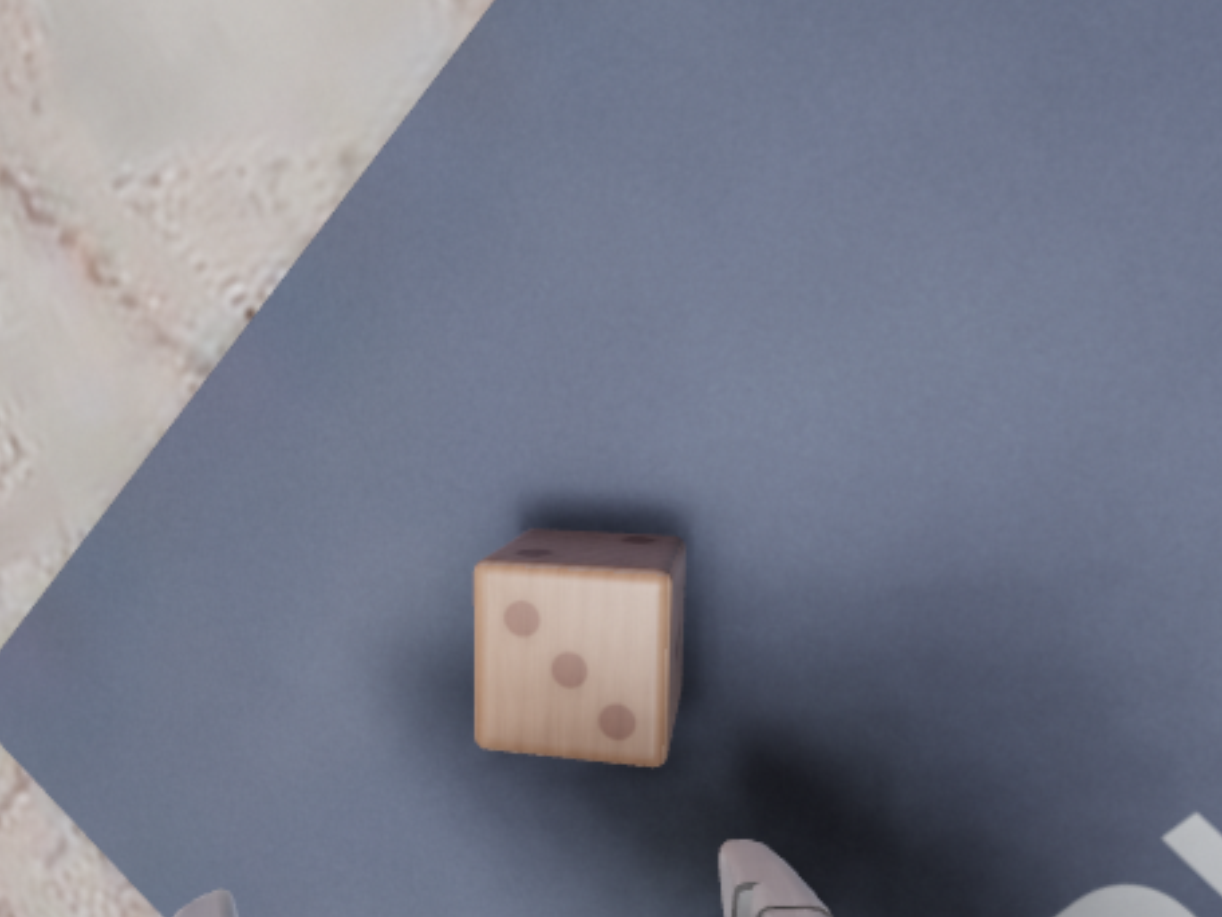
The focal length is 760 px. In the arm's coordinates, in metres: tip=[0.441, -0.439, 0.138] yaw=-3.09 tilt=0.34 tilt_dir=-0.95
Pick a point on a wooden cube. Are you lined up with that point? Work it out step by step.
Wooden cube: pixel (585, 609)
Where the gripper would land: (653, 720)
Gap right in the picture ≈ -0.006 m
Gap up in the picture ≈ 0.029 m
Picture right, in the arm's axes = (cos(yaw), sin(yaw)) = (cos(-3.09), sin(-3.09)) = (-0.999, -0.052)
Picture up, in the arm's axes = (-sin(yaw), cos(yaw)) = (0.052, -0.999)
Move = gap right · picture right + gap up · picture up = -0.006 · (-0.999, -0.052) + 0.029 · (0.052, -0.999) = (0.008, -0.029) m
New position = tip + move = (0.441, -0.439) + (0.008, -0.029) = (0.449, -0.468) m
Distance to move = √(0.008² + (-0.029)²) = 0.030 m
Lined up (within 0.02 m)? 0.030 ≥ 0.02, so no
